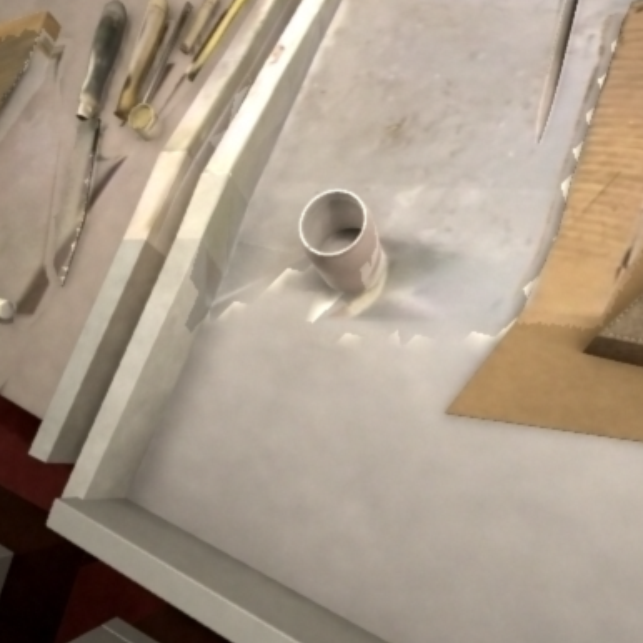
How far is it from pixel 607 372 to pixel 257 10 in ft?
1.412

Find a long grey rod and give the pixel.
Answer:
(548, 85)

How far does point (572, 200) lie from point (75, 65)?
545mm

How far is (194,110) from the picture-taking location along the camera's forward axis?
1.516 ft

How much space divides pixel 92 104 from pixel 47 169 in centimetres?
9.1

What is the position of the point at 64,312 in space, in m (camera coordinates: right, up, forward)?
(-0.285, 0.008, 0.502)

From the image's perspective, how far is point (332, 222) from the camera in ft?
1.353

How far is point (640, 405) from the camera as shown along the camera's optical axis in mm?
362

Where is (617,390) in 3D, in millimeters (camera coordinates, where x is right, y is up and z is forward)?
(205, -54, 367)

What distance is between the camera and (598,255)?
15.40 inches

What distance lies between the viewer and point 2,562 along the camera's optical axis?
456mm

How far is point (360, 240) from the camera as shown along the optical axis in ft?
1.162

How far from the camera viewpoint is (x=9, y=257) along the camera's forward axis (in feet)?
1.768

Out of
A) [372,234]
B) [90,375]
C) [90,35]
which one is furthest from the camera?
[90,35]

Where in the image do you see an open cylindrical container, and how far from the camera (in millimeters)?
(342, 227), 426 millimeters

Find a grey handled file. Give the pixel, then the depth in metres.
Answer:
(87, 150), 0.533 metres

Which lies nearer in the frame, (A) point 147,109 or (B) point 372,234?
(B) point 372,234

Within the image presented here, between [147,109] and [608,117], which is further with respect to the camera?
[147,109]

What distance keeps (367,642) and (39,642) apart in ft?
1.664

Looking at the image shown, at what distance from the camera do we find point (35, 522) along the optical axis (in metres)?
0.583
